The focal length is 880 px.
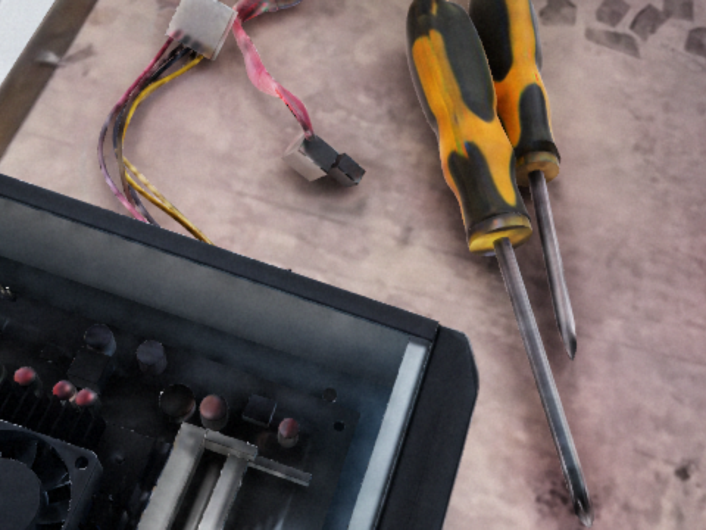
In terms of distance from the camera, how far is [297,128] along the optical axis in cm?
34.6

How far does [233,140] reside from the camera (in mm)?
340

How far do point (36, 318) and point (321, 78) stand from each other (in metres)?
0.149

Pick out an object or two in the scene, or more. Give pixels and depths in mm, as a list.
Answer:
- red cable [344,170]: 325 mm
- long yellow handled screwdriver [486,208]: 308 mm

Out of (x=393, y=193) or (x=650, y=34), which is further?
(x=650, y=34)

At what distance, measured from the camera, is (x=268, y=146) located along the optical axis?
34.1 cm

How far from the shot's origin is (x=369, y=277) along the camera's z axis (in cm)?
31.8

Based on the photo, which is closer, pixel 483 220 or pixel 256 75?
pixel 483 220

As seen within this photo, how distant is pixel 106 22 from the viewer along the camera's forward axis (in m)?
0.361

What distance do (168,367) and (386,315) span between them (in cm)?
8.4

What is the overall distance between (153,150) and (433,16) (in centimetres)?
11.9

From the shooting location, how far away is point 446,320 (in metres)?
0.313

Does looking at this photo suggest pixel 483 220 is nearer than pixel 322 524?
No

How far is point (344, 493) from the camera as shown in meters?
0.277

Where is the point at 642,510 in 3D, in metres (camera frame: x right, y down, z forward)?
(0.096, 0.081, 0.288)

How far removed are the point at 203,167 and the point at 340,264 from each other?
0.065 m

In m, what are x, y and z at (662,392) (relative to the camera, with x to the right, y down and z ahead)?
(0.110, 0.045, 0.309)

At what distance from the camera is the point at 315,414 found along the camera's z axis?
28.3cm
